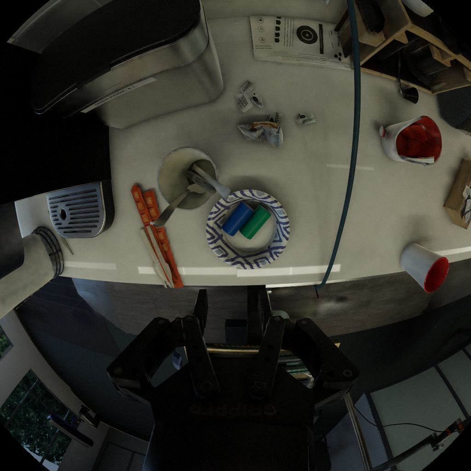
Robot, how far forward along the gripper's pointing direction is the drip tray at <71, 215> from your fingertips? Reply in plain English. The axial distance from the jaws to the drip tray is 21.1cm.
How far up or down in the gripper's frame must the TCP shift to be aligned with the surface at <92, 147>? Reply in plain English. The gripper's vertical error to the surface at <92, 147>, expressed in its own frame, is 17.5cm up.
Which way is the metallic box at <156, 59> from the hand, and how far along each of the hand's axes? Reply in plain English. Measured from the fingertips in the gripper frame, the metallic box at <156, 59> lies 8.0cm to the left, 23.5cm up and 3.8cm forward.
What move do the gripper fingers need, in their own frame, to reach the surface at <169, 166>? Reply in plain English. Reaching the surface at <169, 166> means the fingers travel 9.7cm to the left, 12.0cm up and 14.7cm forward.
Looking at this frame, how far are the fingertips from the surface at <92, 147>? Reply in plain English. Measured at the fingertips, my distance to the surface at <92, 147> is 37.4cm.
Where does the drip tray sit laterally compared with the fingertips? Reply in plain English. With respect to the gripper tips, the lateral displacement of the drip tray is 37.7cm to the left.
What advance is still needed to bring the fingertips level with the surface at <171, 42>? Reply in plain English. The remaining forward travel before the fingers are even with the surface at <171, 42> is 1.8cm.
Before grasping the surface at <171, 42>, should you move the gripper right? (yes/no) no
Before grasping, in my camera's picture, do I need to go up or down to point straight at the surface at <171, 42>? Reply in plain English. In the wrist camera frame, the gripper points at the surface at <171, 42> by going up.
